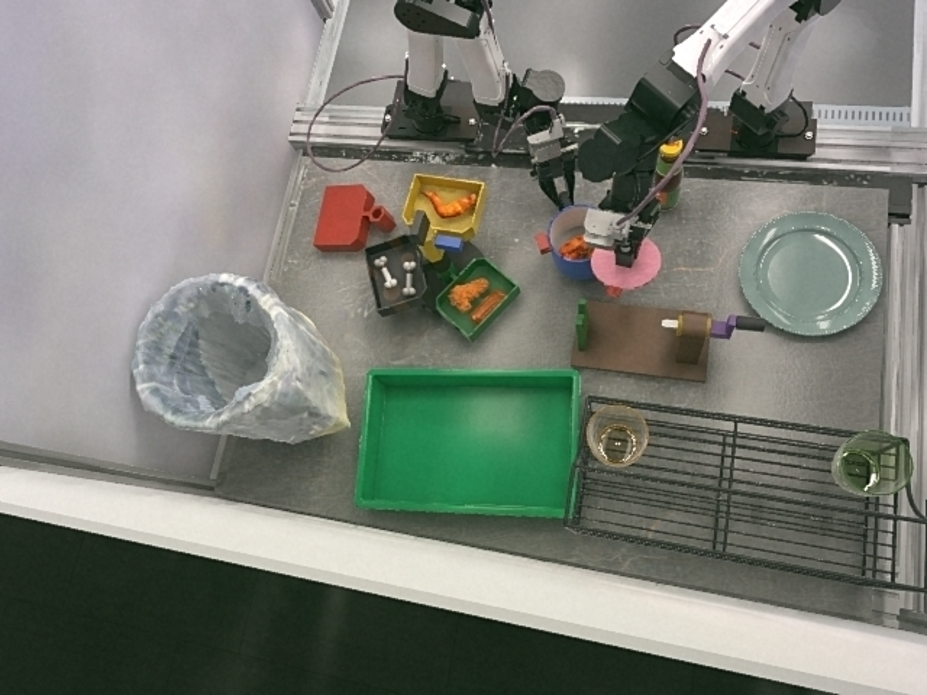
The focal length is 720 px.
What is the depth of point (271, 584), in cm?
204.2
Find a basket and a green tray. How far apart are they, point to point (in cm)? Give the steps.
Basket: at (423, 222), depth: about 114.5 cm
Green tray: at (432, 424), depth: about 127.9 cm
Offset across the image: about 33.8 cm
Depth offset = 127.9 - 114.5 = 13.4 cm
Straight-line distance = sqrt(offset across the image^2 + depth offset^2) = sqrt(33.8^2 + 13.4^2) = 36.4 cm
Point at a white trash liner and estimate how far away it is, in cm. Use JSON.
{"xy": [217, 381], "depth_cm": 128.7}
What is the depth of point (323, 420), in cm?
116.9
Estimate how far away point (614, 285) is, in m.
1.097
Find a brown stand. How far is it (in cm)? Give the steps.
Position in the image: (598, 343)
Edges: (575, 332), (709, 347)
Span in the image = sqrt((709 - 575)^2 + (347 - 332)^2) = 135 px
True span: about 23.3 cm
Depth = focal length * true span / span in the image = 720 * 23.3 / 135 = 124.3 cm
